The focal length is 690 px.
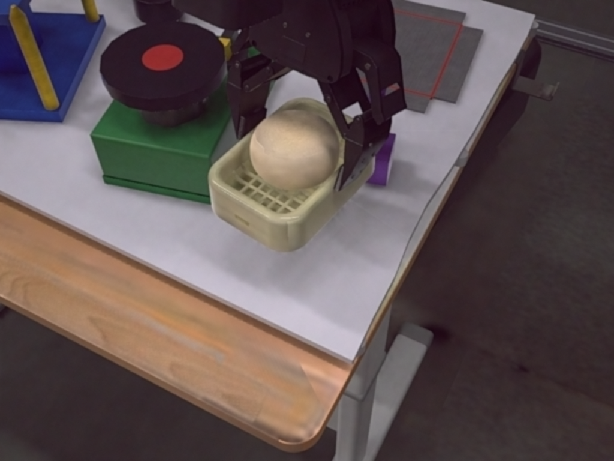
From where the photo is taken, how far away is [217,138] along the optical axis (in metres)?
0.59

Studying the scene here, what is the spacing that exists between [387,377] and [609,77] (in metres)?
1.00

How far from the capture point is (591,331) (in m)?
1.22

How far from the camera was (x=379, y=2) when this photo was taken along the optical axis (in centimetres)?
45.9

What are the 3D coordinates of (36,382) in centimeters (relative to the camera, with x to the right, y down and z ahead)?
(-46.1, 25.8, 117.1)

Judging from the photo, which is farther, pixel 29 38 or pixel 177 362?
pixel 29 38

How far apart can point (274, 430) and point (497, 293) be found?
0.85 meters

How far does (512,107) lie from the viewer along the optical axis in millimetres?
1309

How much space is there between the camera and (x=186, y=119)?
59.5 centimetres

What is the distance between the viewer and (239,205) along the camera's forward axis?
49.1cm

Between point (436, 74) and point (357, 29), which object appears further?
point (436, 74)

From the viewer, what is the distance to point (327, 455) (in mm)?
1086

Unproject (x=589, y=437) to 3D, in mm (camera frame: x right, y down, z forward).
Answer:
(452, 331, 1100)

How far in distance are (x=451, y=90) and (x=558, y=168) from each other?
856 mm

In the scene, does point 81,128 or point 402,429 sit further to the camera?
point 402,429

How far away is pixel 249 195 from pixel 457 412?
754 mm

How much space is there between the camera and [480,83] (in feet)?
2.38

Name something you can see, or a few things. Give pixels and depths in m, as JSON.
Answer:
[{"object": "round cream soap", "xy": [292, 156], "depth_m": 0.485}]
